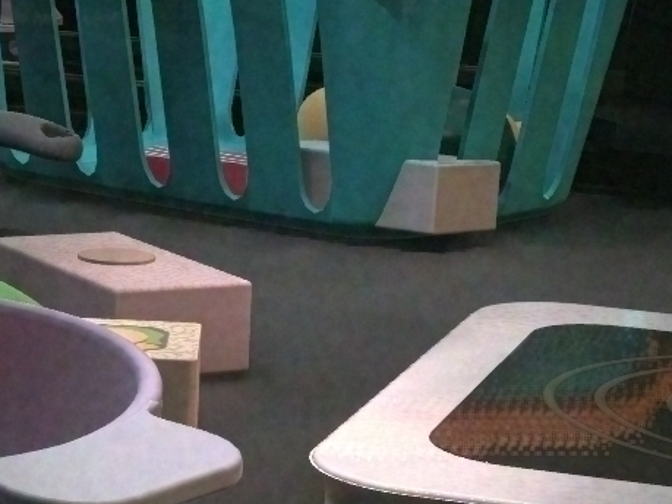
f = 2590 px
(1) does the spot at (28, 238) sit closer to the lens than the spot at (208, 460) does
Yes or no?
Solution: no
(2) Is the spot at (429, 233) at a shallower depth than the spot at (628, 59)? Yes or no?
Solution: yes
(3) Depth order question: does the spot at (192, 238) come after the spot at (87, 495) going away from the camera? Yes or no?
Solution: yes
